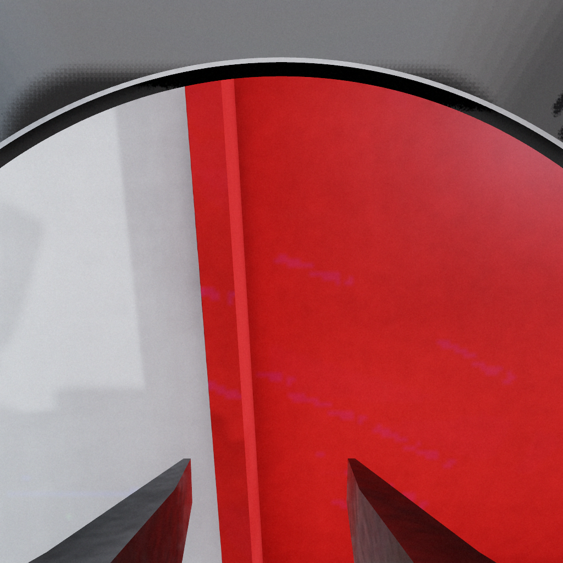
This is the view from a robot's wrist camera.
Please compare the point at 511,80 and the point at 71,407 and say which is nearer to the camera.
point at 511,80
What distance is the point at 422,169 from the camera at? Answer in centimeters. Leave out the unit.
14.5
I'd like the distance from the camera to the point at 418,434. Answer in centimeters. Leave out the unit.
16.1
